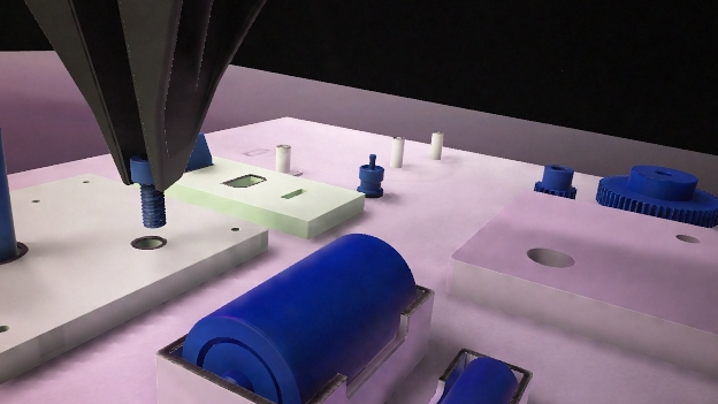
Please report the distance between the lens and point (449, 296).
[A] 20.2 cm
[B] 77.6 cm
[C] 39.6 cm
A
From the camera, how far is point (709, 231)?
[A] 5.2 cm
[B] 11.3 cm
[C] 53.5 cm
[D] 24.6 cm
D
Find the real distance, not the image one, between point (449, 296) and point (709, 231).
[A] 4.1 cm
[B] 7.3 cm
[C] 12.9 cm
C
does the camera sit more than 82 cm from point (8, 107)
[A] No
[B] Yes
A
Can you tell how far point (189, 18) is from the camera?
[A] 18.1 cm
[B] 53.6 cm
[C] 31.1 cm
A
